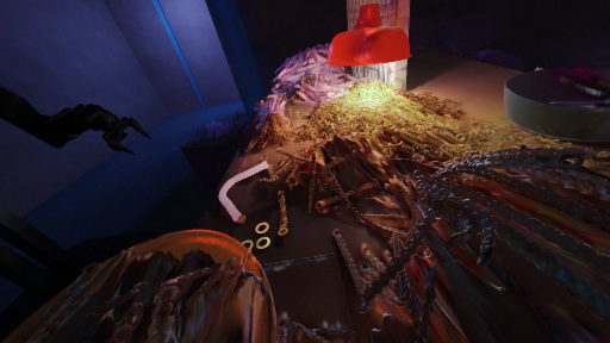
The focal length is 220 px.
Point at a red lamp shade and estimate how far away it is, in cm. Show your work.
Location: (388, 42)
Opposite edges: (333, 37), (404, 31)
Apparent size = √((404 − 333)² + (37 − 31)²) = 71 px
Real size ≈ 21.0 cm
Depth = focal length × real size ÷ apparent size = 220 × 21.0 ÷ 71 = 65.1 cm
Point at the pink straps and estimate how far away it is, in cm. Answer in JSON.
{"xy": [322, 95], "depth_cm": 102.8}
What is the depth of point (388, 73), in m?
0.905
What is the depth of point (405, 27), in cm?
80.1
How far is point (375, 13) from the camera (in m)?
0.653
